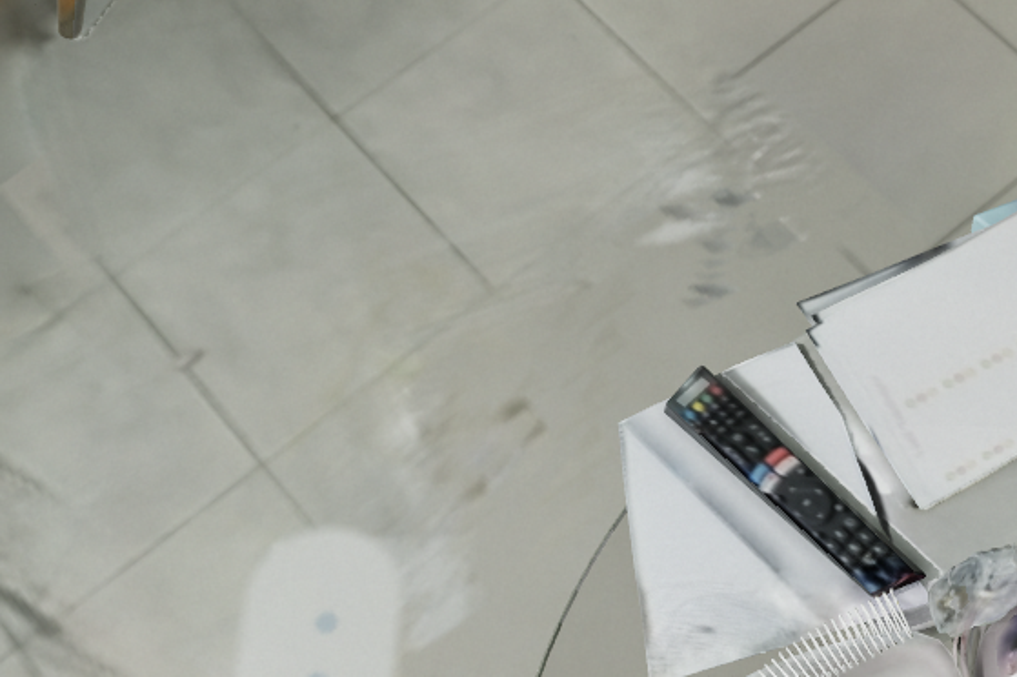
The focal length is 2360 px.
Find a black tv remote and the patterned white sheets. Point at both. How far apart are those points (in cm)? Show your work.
Black tv remote: pixel (852, 534), depth ≈ 152.8 cm
Patterned white sheets: pixel (986, 332), depth ≈ 160.4 cm
Difference across the image ≈ 16.0 cm
Depth difference = 160.4 - 152.8 = 7.6 cm
Distance = √(difference across the image² + depth difference²) = √(16.0² + 7.6²) = 17.7 cm
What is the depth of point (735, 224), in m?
2.570
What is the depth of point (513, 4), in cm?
273.6
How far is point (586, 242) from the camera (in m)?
2.574
